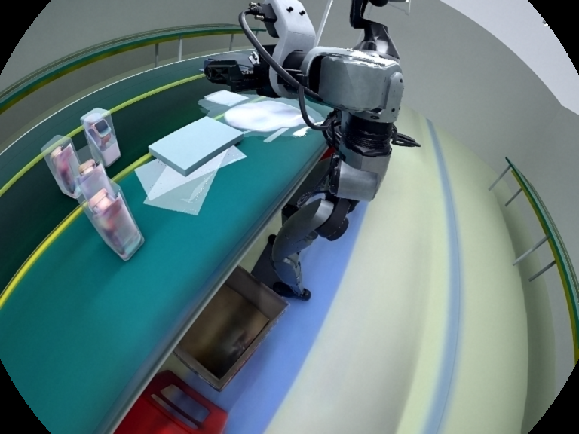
> Tell me: the point at (x=308, y=224) or the point at (x=118, y=370), which is nearer the camera?
(A) the point at (x=308, y=224) (B) the point at (x=118, y=370)
B
> What's the distance between the point at (x=148, y=208) and the translucent plastic bag near (x=154, y=172)?
(A) 0.178 m (B) 0.098 m
B
> How far is the point at (x=189, y=279) located from the point at (x=118, y=370)?
(A) 0.101 m (B) 0.030 m (C) 0.187 m (D) 0.055 m
C
> Does the camera see the point at (x=394, y=306) from a shorter distance than the translucent plastic bag near (x=154, y=172)?
(A) No (B) Yes
A
> Am I right that the point at (x=148, y=208) is closer to the camera than the point at (x=253, y=297), or not?
(A) Yes (B) No
A
> How far from the point at (x=308, y=224) is the point at (x=253, y=297)?
(A) 0.320 m (B) 0.589 m
A
> So which is further, the point at (x=268, y=429) or the point at (x=189, y=279)?
(A) the point at (x=189, y=279) (B) the point at (x=268, y=429)
B
